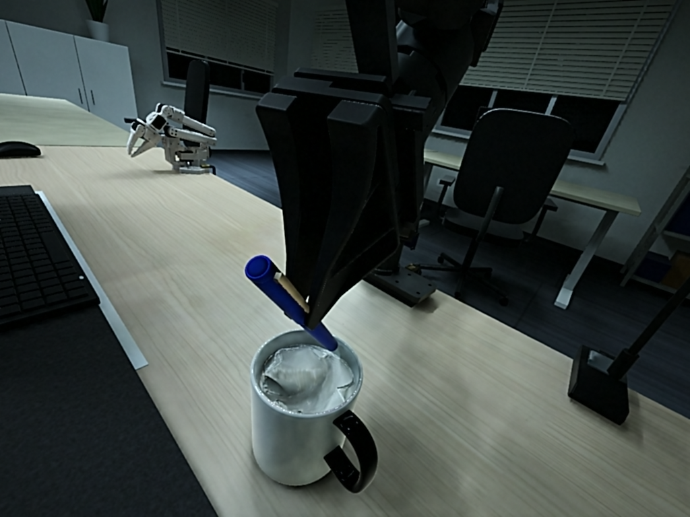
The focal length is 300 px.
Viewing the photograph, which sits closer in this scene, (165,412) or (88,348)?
(165,412)

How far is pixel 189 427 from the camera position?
0.257 m

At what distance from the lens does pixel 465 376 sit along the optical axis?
0.360 meters

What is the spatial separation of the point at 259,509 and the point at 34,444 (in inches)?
6.93

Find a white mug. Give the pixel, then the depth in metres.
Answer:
(279, 431), 0.197 metres

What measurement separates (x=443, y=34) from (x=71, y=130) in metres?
1.626

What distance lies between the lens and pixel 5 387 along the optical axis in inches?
10.15

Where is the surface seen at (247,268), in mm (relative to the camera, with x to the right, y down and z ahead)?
(-43, 5, 133)

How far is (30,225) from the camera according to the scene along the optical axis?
1.563ft

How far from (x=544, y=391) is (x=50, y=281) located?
61.3 centimetres

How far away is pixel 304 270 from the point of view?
7.20 inches

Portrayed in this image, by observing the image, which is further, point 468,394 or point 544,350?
point 544,350

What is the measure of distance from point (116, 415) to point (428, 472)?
26.7 centimetres

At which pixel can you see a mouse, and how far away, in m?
[29, 149], 0.827 m

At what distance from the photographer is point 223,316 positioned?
0.386 m

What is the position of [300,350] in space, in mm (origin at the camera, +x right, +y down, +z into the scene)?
(-38, 78, 255)

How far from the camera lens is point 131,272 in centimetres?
43.9

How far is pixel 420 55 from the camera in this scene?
16.8cm

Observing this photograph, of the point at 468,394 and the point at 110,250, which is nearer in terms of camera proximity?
the point at 468,394
